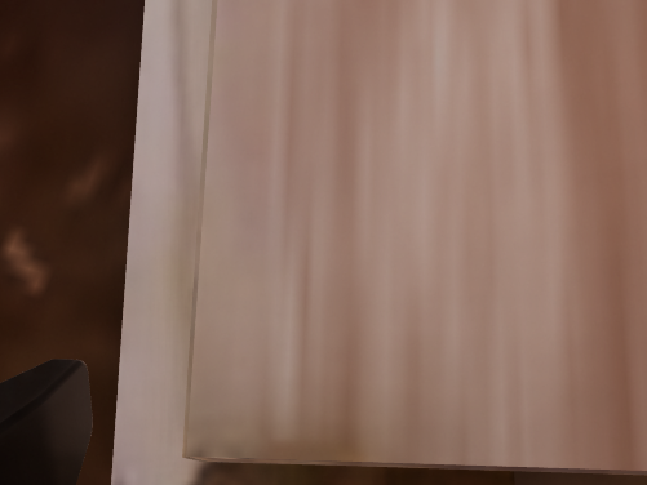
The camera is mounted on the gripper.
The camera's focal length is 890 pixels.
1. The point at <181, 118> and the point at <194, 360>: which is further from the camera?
The point at <181, 118>, it's more distant.
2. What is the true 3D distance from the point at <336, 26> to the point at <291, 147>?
Looks like 2.1cm.
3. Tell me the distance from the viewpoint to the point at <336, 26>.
The camera is 14.0cm from the point at <336, 26>.
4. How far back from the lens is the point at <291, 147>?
Depth: 13.5cm.
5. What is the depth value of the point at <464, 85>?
Estimated at 13.6cm.
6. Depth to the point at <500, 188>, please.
I'd estimate 13.2cm.
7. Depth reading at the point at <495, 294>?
I'd estimate 12.7cm.
